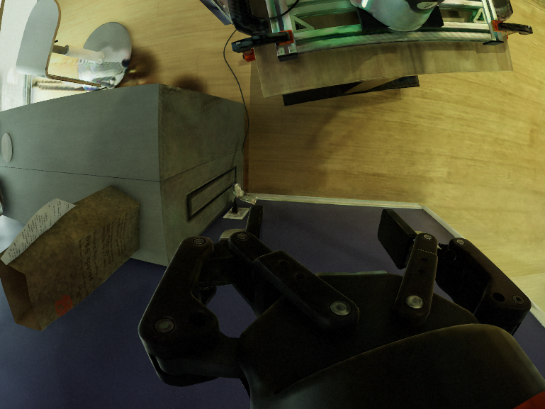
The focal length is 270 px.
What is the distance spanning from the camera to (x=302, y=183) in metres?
1.340

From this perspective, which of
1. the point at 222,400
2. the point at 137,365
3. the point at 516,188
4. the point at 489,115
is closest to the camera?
the point at 222,400

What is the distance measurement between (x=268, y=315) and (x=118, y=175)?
664 mm

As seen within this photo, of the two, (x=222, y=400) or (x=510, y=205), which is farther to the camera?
(x=510, y=205)

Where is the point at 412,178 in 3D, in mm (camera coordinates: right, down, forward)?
(722, -125, 1242)

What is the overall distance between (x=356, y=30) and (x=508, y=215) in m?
1.575

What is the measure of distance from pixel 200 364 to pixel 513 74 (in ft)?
5.997

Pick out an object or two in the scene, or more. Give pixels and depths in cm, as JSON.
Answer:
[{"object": "brown paper bag", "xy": [55, 276], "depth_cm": 35.6}, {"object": "white bar stool", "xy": [42, 32], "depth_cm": 72.7}]

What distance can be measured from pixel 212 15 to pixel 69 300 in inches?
55.11

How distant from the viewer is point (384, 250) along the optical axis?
0.789 m

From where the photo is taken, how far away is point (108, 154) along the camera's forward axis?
0.591 metres

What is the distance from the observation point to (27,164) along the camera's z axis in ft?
2.176

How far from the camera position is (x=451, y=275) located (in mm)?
113

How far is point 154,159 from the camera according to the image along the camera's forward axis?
57.4 centimetres

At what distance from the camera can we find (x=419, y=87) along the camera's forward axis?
110.1 cm

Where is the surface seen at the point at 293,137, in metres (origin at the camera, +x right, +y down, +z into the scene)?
(0.100, -0.326, 1.279)

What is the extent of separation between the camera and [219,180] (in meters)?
1.013

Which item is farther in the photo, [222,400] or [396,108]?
[396,108]
